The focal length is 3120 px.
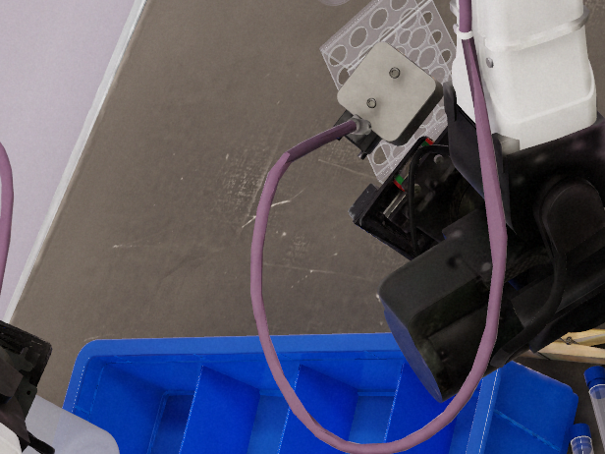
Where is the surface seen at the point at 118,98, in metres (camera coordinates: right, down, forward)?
(-0.130, -0.091, 2.208)

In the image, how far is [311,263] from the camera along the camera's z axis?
6.604 feet

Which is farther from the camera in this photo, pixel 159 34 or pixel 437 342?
pixel 159 34

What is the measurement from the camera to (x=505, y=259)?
1.516 meters

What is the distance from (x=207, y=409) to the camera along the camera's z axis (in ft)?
6.382

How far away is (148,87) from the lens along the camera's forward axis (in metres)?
2.191

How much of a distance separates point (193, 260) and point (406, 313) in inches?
20.73

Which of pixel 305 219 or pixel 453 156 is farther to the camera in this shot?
pixel 305 219

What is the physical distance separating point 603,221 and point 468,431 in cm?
33.1

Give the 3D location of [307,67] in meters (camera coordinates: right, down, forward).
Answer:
(0.004, -0.107, 2.091)

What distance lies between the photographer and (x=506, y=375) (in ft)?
5.817

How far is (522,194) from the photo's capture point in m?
1.537

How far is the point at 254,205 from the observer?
2.070 meters

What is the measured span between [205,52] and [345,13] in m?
0.125

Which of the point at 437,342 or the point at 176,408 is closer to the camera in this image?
the point at 437,342

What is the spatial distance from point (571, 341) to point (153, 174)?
1.405 feet

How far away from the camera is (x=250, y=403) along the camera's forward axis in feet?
6.477
